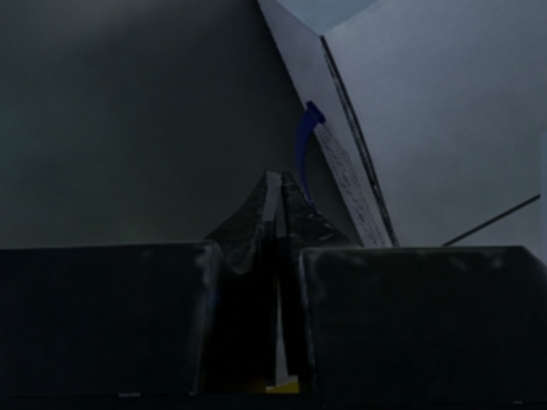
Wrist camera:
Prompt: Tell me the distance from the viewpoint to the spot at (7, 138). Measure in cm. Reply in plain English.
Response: From where the picture was taken, the spot at (7, 138) is about 20.4 cm away.

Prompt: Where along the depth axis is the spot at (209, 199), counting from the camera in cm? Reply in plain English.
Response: Measured from the camera, the spot at (209, 199) is 25.7 cm away.

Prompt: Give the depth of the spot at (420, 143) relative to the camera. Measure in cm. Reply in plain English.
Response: The distance from the camera to the spot at (420, 143) comes out to 14.6 cm.

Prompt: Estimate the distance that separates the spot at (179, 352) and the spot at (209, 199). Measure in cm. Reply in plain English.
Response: The segment joining the spot at (179, 352) and the spot at (209, 199) has a length of 22.9 cm.

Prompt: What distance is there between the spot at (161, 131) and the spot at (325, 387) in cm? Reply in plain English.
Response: The actual distance between the spot at (161, 131) and the spot at (325, 387) is close to 20.9 cm.

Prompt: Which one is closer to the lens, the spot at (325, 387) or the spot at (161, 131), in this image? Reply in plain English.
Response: Of the spot at (161, 131) and the spot at (325, 387), the one nearer the lens is the spot at (325, 387).

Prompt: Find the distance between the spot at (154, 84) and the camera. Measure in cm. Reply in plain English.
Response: The spot at (154, 84) sits 20.8 cm from the camera.

